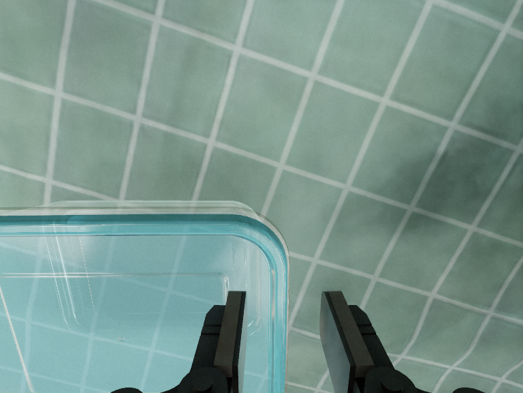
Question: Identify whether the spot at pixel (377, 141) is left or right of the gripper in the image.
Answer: Right.

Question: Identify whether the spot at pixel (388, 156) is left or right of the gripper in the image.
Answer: Right.

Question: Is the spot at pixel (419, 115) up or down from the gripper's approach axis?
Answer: Up.

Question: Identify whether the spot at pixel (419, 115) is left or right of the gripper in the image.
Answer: Right.

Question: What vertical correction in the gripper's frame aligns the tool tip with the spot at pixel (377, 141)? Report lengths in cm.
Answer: Up by 5.7 cm.

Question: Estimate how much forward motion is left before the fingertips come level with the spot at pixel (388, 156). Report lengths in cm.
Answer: 7.1 cm.

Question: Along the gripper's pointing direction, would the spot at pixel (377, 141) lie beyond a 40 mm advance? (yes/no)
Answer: Yes.

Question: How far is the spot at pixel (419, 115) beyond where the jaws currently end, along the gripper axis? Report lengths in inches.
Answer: 2.8 in.

